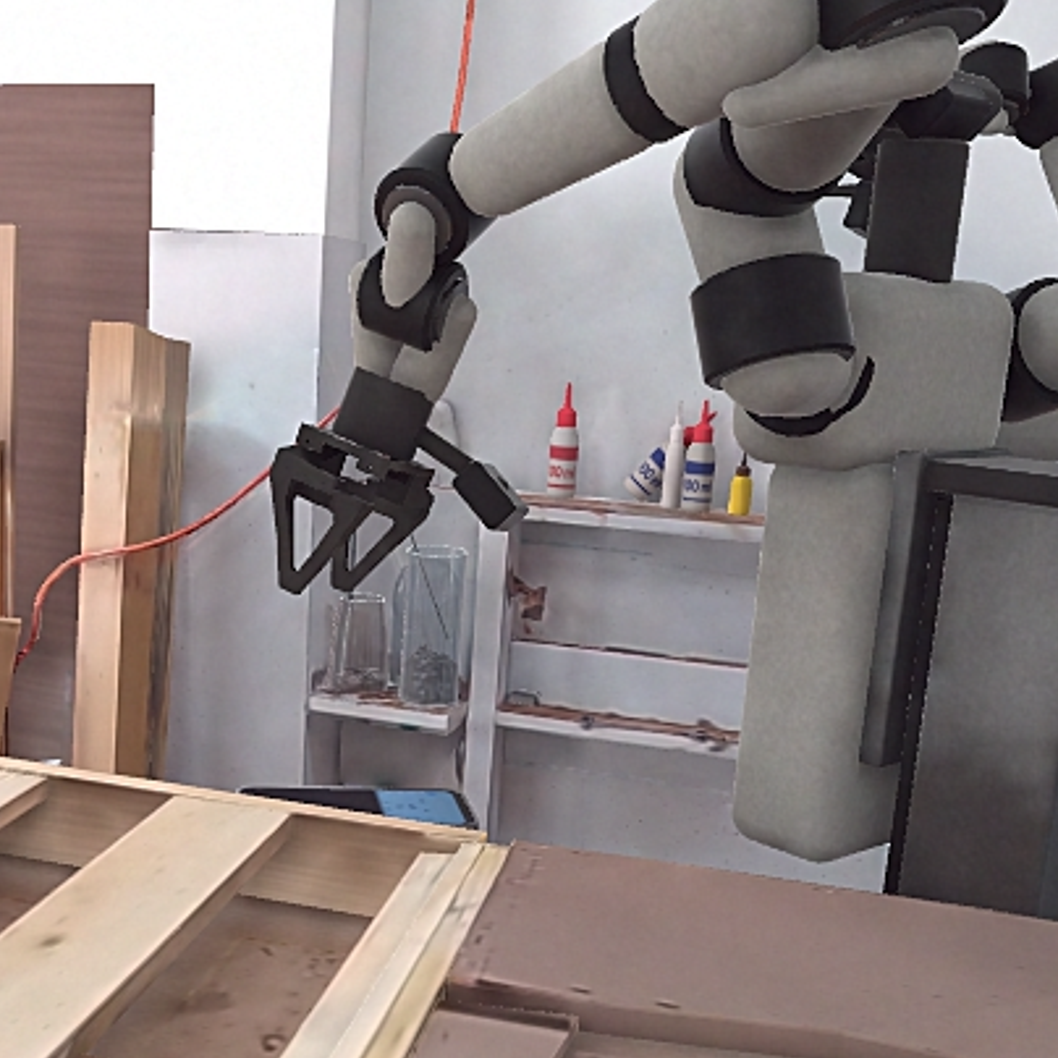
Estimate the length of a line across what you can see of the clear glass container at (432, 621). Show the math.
Real size: about 22.1 cm
Opposite edges: (427, 706), (437, 544)
Size in pixels = sqrt((437 - 427)^2 + (706 - 544)^2) = 162 px
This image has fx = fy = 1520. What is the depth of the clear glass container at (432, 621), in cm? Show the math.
Depth = focal length * real size / size in pixels = 1520 * 22.1 / 162 = 207.4 cm
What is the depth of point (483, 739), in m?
2.066
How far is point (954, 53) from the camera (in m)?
0.724
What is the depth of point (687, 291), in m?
1.971
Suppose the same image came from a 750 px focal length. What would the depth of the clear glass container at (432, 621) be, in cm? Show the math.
Depth = focal length * real size / size in pixels = 750 * 22.1 / 162 = 102.3 cm
